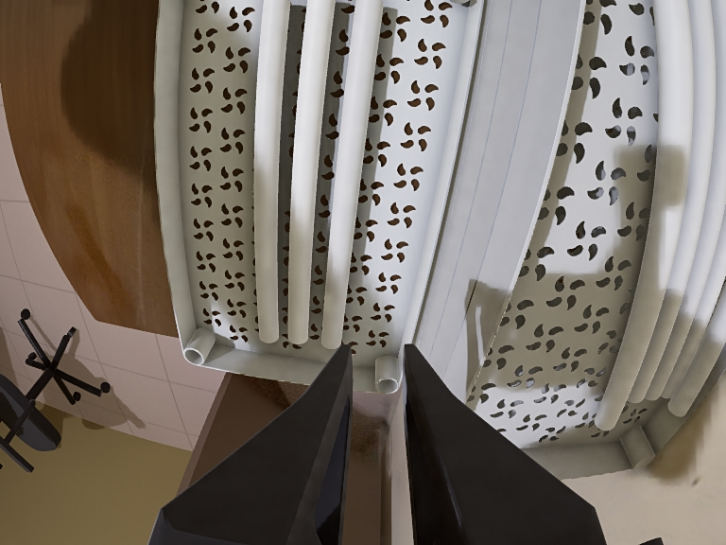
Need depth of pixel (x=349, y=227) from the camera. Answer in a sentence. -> Looking through the camera, pixel (x=349, y=227) is about 10.0 inches away.
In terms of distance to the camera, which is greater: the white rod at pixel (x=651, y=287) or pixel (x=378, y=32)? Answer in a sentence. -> Of the pair the white rod at pixel (x=651, y=287) and pixel (x=378, y=32), the one farther out is pixel (x=378, y=32).
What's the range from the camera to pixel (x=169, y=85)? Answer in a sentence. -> Measured from the camera, pixel (x=169, y=85) is 8.2 inches away.
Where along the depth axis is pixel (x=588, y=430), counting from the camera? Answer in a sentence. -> The z-distance from the camera to pixel (x=588, y=430) is 9.0 inches.
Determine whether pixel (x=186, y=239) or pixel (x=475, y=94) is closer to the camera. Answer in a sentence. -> The nearer to the camera, of pixel (x=186, y=239) and pixel (x=475, y=94), is pixel (x=475, y=94).
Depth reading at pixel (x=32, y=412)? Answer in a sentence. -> Along the camera's viewing axis, pixel (x=32, y=412) is 41.6 inches out.
